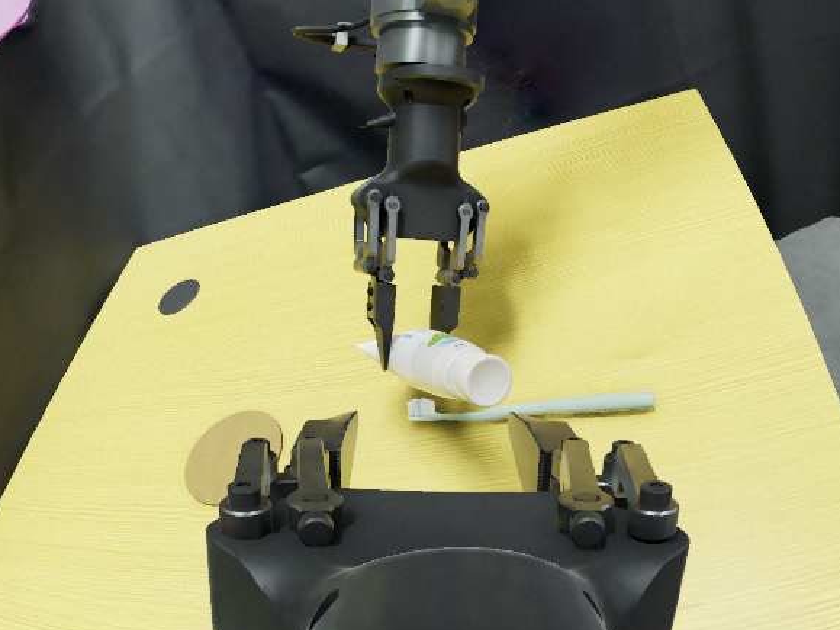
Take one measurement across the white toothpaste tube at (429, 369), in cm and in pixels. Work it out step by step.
Actual span ≈ 3.8 cm
Endpoints: (422, 390), (444, 332)
Span in pixels = √((444 - 422)² + (390 - 332)²) = 62 px
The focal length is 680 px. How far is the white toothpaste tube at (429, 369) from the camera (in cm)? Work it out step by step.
Depth = focal length · actual span / span in pixels = 680 · 3.8 / 62 = 41.7 cm
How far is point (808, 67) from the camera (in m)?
1.185
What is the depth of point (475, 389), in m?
0.345
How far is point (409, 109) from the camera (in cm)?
44.2
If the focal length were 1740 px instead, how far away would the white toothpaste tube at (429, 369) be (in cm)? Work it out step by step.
Depth = focal length · actual span / span in pixels = 1740 · 3.8 / 62 = 106.6 cm
